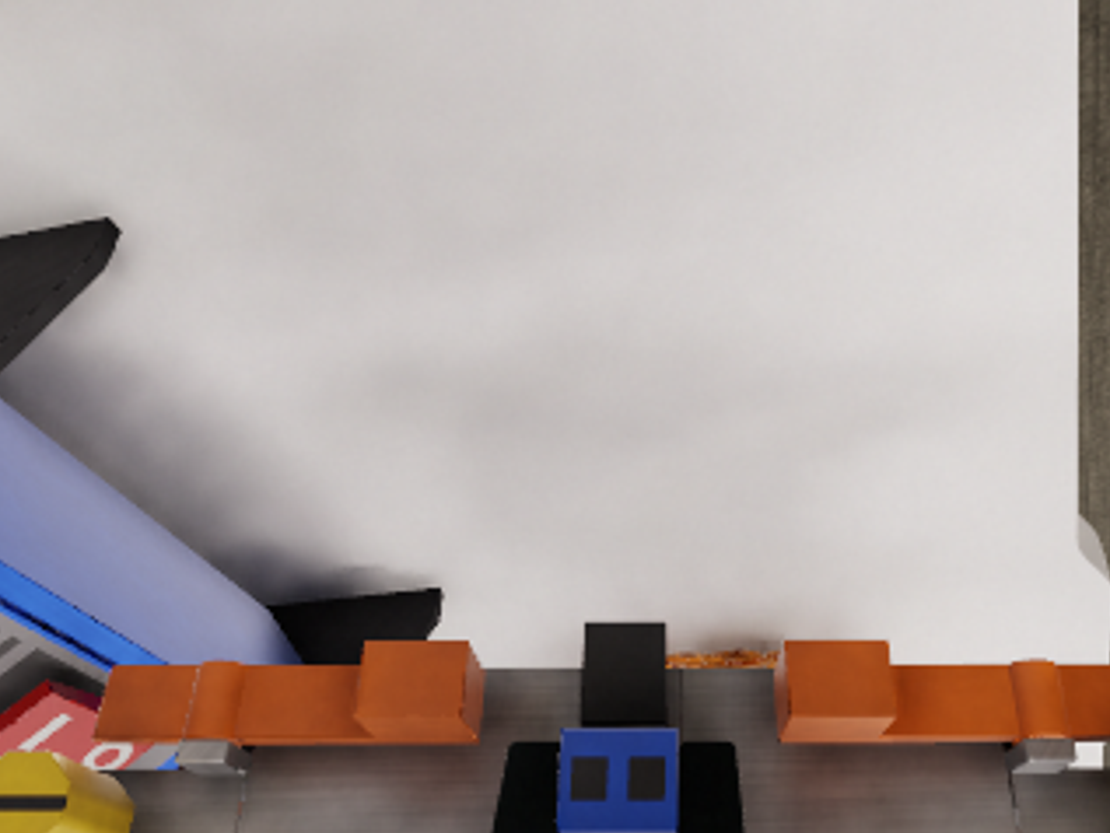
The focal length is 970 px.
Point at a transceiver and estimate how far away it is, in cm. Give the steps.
Position in the image: (632, 810)
Endpoints: (557, 798), (678, 798)
Span in pixels = 678 - 557 = 121 px
Actual span: about 1.4 cm
Depth = focal length * actual span / span in pixels = 970 * 1.4 / 121 = 11.2 cm
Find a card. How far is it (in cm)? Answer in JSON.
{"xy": [964, 764], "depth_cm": 15.9}
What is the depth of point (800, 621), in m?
0.425
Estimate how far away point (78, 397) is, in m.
0.292
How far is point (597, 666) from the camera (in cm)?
13.8
